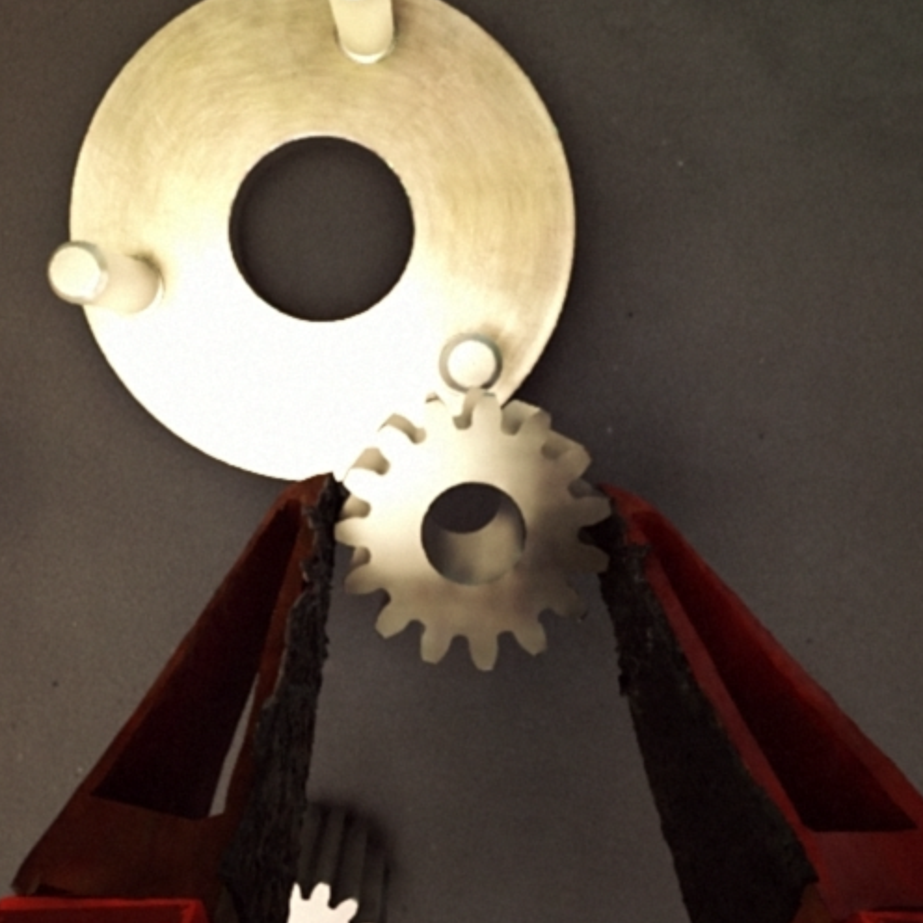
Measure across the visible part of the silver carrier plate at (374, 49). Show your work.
True size ~ 13.7 cm
Edges: (119, 377), (522, 71)
Size in pixels = sqrt((522 - 119)**2 + (377 - 71)**2) = 506 px
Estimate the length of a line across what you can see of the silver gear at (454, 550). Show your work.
True size ~ 4.3 cm
Edges: (379, 634), (560, 434)
Size in pixels = sqrt((560 - 379)**2 + (634 - 434)**2) = 270 px
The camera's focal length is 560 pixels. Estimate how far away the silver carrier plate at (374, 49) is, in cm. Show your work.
Depth = focal length * true size / size in pixels = 560 * 13.7 / 506 = 15.2 cm
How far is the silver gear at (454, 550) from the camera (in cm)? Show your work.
Depth = focal length * true size / size in pixels = 560 * 4.3 / 270 = 8.9 cm
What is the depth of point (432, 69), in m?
0.15
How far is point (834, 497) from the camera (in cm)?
15.9
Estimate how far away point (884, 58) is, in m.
0.15
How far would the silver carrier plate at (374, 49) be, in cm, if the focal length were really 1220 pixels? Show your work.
Depth = focal length * true size / size in pixels = 1220 * 13.7 / 506 = 33.0 cm
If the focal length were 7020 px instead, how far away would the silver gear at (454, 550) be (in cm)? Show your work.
Depth = focal length * true size / size in pixels = 7020 * 4.3 / 270 = 111.8 cm
